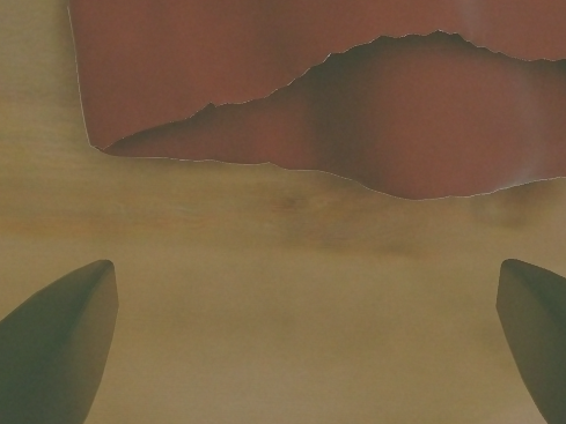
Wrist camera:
In camera coordinates, the point at 75,330 has a depth of twelve centimetres.
The distance between the lens and the point at 157,6 is twenty-one centimetres.
Measured from the camera, the point at 506,325 is fifteen centimetres away.
The depth of the point at 148,126 is twenty-one centimetres.
The range from the camera to the point at 210,157 is twenty-three centimetres.
From where the picture was taken, the point at 218,184 is about twenty-four centimetres away.
